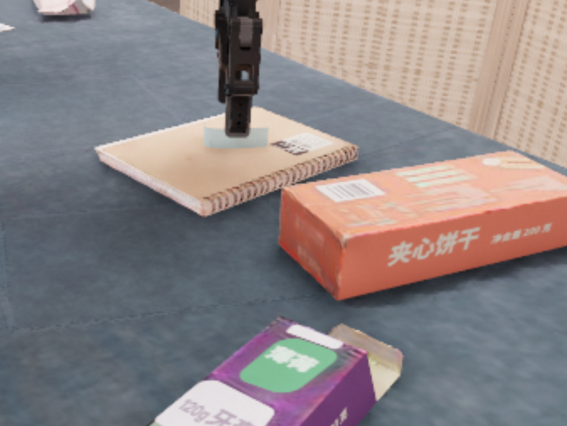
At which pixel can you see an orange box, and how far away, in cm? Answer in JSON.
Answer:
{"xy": [439, 201], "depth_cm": 56.5}

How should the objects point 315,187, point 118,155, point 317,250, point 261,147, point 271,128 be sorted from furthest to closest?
1. point 271,128
2. point 261,147
3. point 118,155
4. point 315,187
5. point 317,250

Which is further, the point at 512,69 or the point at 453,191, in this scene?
the point at 512,69

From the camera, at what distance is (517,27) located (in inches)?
59.30

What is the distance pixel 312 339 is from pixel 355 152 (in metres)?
0.37

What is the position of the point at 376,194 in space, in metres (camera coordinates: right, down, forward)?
(0.068, -0.013, 0.566)

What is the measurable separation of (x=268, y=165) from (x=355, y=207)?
17.4 cm

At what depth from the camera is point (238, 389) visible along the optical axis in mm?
365

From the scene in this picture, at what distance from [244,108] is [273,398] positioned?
1.101ft

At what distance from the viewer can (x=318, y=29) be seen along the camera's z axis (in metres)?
1.63

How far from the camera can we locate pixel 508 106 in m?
1.55

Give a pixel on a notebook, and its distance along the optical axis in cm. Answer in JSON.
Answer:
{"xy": [293, 154], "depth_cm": 72.8}

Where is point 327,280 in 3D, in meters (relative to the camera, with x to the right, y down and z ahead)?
(0.031, 0.048, 0.529)

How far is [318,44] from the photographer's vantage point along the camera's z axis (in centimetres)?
164.6

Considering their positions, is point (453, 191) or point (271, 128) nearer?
point (453, 191)

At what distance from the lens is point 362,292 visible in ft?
1.74

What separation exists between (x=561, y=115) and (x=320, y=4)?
534mm

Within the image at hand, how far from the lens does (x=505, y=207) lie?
1.849 ft

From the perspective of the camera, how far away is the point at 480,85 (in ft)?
5.20
